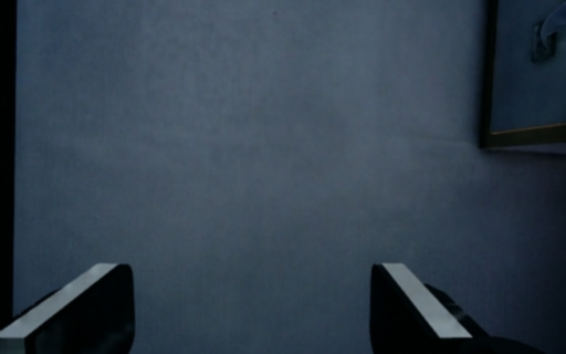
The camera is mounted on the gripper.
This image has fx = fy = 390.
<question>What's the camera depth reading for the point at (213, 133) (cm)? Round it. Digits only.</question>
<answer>35</answer>
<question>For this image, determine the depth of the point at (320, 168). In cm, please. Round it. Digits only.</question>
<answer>36</answer>
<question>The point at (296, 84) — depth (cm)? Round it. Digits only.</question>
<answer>36</answer>
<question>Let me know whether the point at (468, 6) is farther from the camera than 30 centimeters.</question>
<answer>Yes</answer>
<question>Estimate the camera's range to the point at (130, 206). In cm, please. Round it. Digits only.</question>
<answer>34</answer>
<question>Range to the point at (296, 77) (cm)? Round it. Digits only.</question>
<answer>36</answer>
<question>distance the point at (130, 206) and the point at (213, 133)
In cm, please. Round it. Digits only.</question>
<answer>10</answer>
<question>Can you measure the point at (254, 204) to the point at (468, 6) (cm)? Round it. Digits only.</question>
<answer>28</answer>
